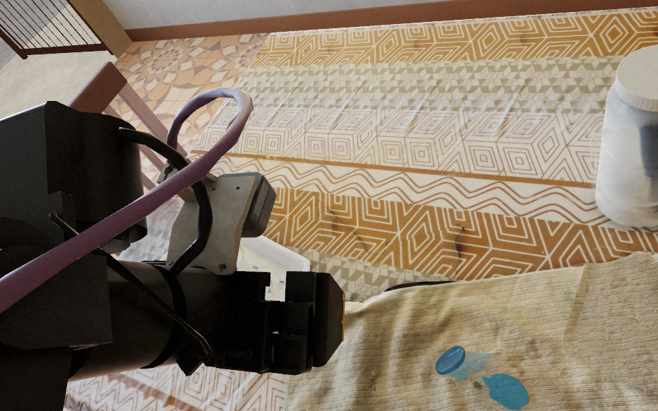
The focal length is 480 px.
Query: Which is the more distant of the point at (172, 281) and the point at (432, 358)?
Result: The point at (432, 358)
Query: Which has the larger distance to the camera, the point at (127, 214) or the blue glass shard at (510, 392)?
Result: The blue glass shard at (510, 392)
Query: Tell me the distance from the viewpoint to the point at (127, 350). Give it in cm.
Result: 22.2 centimeters
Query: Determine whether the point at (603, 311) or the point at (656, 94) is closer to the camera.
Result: The point at (656, 94)
